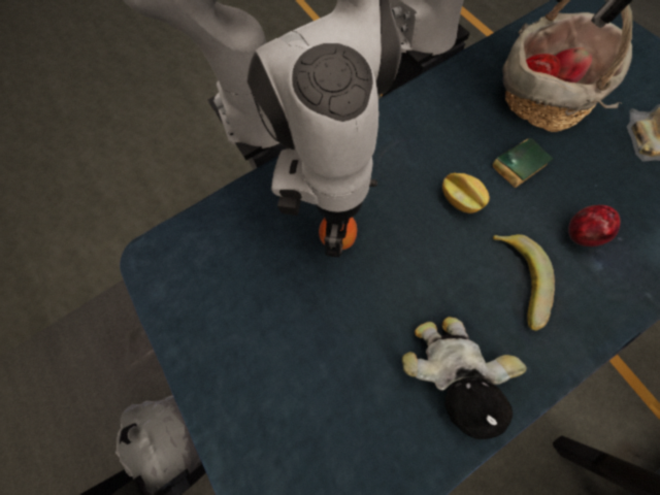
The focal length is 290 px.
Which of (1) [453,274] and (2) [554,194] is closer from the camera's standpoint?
(1) [453,274]

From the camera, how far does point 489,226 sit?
61.3 centimetres

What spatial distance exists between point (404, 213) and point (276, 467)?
52.5 cm

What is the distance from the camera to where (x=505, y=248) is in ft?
1.957

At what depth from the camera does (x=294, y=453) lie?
1.641ft

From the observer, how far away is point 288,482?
488 millimetres

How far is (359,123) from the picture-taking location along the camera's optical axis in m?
0.255

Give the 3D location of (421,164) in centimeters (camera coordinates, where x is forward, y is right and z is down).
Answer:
(66.7, 20.7, -18.8)

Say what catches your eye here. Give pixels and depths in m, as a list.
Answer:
- yellow banana (541, 295): 0.531 m
- dark red fruit (603, 222): 0.527 m
- basket (558, 31): 0.642 m
- yellow star fruit (470, 201): 0.579 m

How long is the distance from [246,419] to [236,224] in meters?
0.378

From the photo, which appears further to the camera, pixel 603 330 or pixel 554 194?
pixel 554 194

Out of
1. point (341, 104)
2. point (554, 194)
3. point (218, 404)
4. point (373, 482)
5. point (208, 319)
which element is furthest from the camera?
point (554, 194)

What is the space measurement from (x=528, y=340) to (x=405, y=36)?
0.770 meters

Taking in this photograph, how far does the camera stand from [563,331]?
0.541m

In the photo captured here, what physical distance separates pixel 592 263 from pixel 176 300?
0.828 m

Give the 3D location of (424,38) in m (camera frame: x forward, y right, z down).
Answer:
(0.728, 0.233, -0.517)

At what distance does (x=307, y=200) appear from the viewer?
395 mm

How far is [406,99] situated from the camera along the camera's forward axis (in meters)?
0.727
